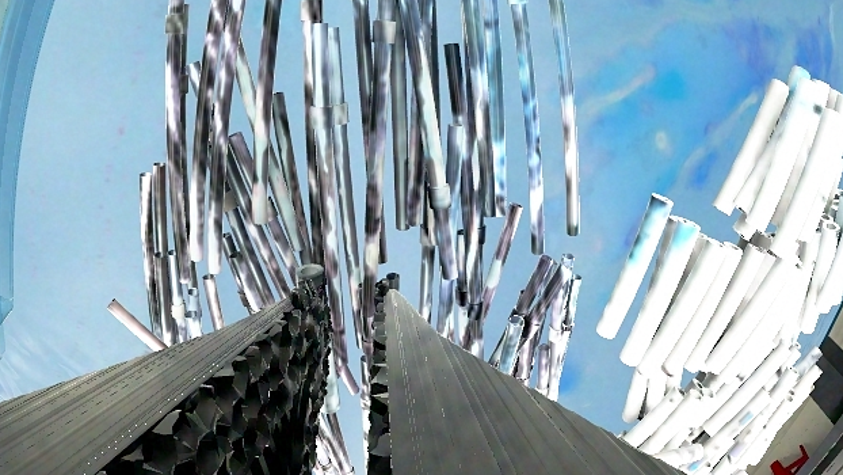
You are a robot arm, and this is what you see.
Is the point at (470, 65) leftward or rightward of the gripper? Right.
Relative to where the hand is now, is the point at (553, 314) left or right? Right.
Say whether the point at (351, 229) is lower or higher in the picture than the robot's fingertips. Higher.
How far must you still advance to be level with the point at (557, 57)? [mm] 12 mm.
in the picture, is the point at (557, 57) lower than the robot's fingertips No.
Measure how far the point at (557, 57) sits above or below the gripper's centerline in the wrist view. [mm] Up 53 mm.
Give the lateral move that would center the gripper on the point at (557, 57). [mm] Right 43 mm.
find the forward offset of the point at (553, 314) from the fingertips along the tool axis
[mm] 8 mm.
